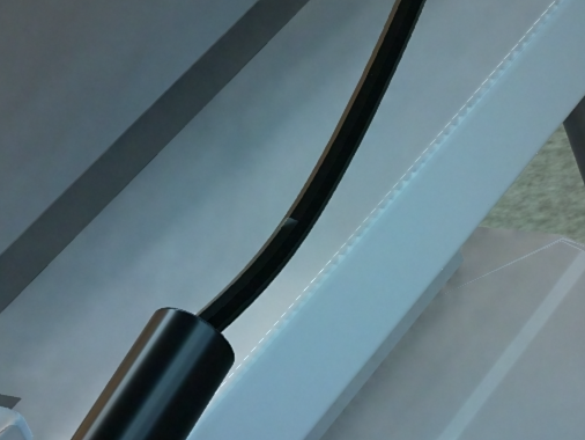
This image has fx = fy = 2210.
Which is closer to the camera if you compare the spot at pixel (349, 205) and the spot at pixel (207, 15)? the spot at pixel (349, 205)
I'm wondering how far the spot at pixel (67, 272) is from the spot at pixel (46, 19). 9 centimetres
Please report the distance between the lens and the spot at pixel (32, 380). 62 centimetres
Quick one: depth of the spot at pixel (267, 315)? 61 centimetres
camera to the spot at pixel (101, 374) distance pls 61 centimetres
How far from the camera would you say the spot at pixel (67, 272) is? 67 centimetres
